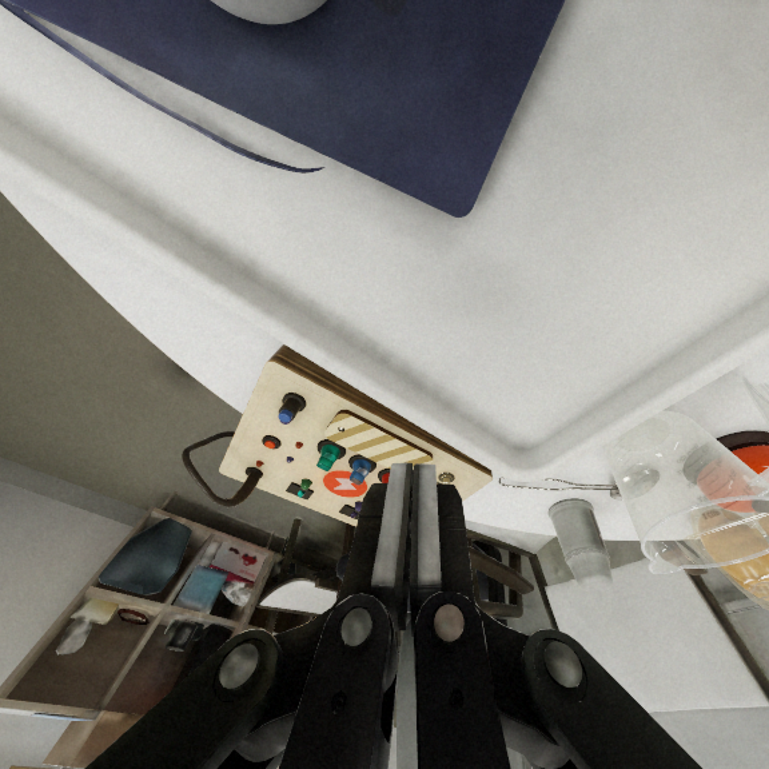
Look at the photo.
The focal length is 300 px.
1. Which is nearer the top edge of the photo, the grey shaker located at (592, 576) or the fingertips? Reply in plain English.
The fingertips are nearer the top of the photo than the grey shaker located at (592, 576).
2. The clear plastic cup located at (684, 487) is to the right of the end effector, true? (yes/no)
yes
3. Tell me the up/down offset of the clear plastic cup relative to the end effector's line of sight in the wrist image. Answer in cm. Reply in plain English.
The vertical component of the clear plastic cup's offset from the gripper axis, in the wrist image, is 6.1 centimetres down.
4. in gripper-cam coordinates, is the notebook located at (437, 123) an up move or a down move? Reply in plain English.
As shown by the wrist cam, the gripper reaches the notebook in aim by moving up.
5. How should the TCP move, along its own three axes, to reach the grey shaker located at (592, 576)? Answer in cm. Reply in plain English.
The hand-frame displacement from the fingertips to the grey shaker located at (592, 576) is 14.5 centimetres right, 19.3 centimetres down and 7.5 centimetres forward.
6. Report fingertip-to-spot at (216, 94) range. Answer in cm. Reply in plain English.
The straight-line distance between the gripper tips and the spot at (216, 94) is 17.3 centimetres.
